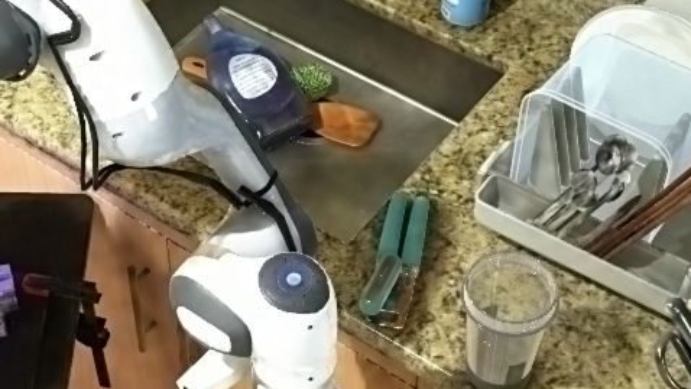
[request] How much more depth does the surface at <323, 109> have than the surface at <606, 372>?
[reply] 0.48 m
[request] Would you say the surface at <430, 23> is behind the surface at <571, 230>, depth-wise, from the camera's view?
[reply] yes
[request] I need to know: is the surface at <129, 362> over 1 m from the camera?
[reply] yes
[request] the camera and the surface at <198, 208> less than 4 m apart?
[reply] yes
